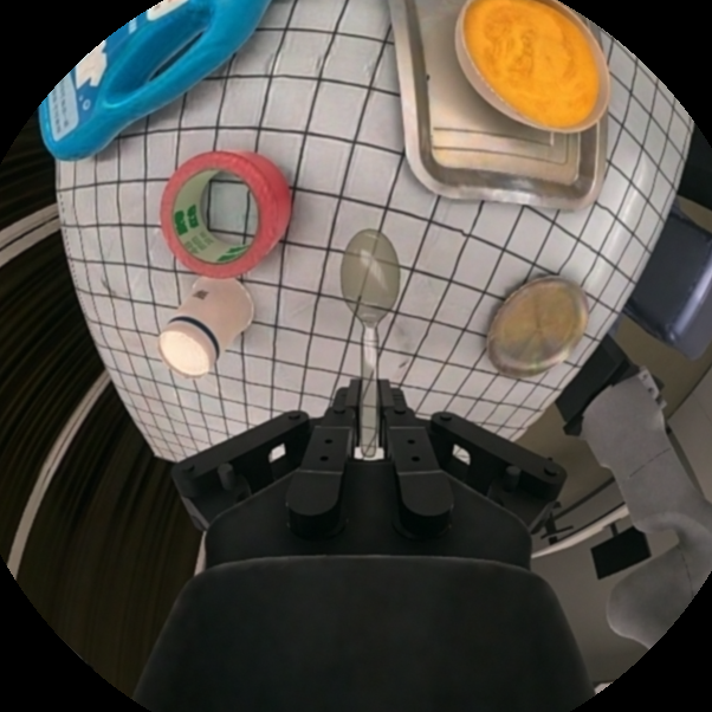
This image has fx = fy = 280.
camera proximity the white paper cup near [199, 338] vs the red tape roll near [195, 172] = The red tape roll.
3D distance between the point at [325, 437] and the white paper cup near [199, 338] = 15.7 cm.
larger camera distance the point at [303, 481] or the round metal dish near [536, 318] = The round metal dish near [536, 318].
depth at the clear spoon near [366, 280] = 14.1 cm.
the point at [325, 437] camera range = 8.7 cm.
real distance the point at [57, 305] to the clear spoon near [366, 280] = 66.8 cm.
